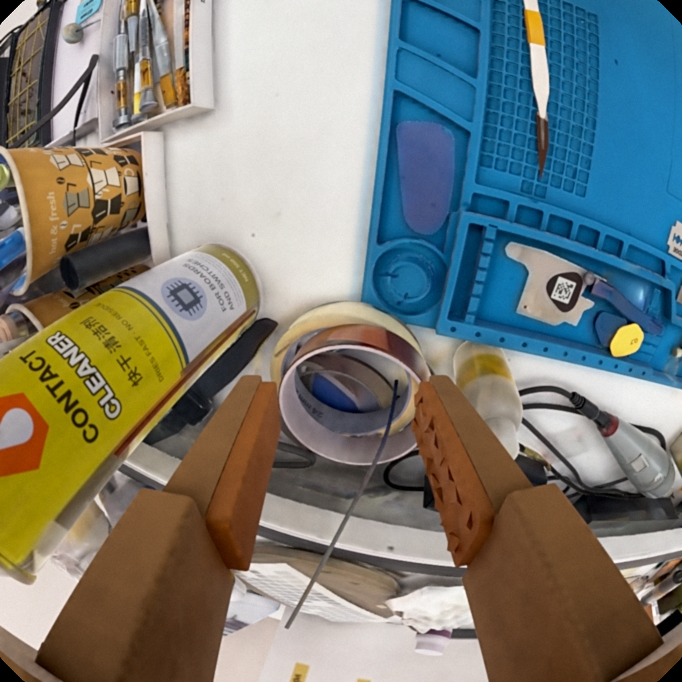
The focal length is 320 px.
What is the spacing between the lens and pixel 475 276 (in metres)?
0.157

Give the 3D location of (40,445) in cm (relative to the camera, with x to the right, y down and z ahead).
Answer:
(-8.9, 3.1, 6.2)

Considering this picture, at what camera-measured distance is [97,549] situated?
141mm

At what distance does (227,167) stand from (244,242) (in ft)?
0.161

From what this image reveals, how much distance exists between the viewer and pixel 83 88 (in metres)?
0.133

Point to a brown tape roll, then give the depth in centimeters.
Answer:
(332,361), 20.6 centimeters

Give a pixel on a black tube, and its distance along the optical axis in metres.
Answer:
[105, 263], 0.147 metres

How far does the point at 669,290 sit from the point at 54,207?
13.76 inches

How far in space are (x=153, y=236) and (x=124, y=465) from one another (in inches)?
6.14

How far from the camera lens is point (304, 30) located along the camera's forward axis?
11.7cm

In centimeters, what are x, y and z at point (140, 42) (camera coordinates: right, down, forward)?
(-13.3, -19.8, 11.5)

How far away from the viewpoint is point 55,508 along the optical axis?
6.1 cm

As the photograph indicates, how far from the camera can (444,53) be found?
10.9 cm

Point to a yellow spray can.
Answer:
[147, 323]

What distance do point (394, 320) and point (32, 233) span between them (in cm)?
19.6

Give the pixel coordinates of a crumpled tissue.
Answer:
[422,613]

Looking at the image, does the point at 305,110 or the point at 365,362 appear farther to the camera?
the point at 365,362

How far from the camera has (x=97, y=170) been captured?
4.99 inches

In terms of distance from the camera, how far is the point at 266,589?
8.23 inches

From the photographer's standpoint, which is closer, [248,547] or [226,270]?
[248,547]

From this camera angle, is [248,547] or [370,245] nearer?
[248,547]
